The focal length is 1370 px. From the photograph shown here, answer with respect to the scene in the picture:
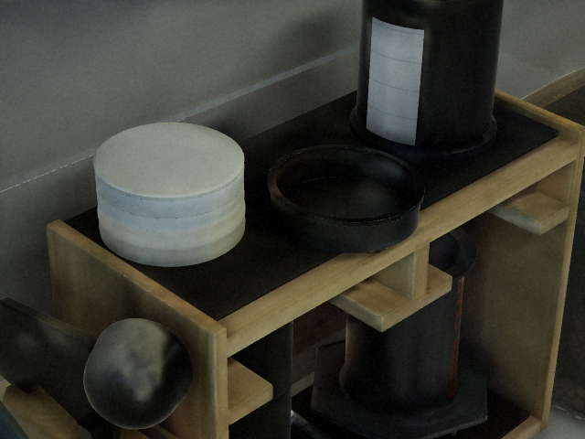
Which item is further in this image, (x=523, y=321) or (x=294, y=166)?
(x=523, y=321)

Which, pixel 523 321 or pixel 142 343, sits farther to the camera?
pixel 523 321

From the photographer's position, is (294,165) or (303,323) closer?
(294,165)

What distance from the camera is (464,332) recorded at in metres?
0.81

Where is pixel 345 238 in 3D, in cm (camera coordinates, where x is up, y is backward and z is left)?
(-0.8, -59.6, -2.3)

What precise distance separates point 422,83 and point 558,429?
25.7 cm

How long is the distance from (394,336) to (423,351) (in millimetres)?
19

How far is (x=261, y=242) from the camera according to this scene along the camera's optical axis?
605 mm

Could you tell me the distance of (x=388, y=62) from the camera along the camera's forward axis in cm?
65.2

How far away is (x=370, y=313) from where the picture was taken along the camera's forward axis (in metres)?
0.63

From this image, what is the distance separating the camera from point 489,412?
0.79 metres

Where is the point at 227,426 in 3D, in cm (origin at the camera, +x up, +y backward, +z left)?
(-8.6, -57.2, 2.7)

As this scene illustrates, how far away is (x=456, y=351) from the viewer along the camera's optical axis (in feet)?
2.46

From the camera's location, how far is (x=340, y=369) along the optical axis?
30.77 inches

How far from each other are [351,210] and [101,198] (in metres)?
0.12

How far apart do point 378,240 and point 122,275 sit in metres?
0.11

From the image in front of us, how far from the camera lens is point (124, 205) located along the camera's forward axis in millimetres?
578
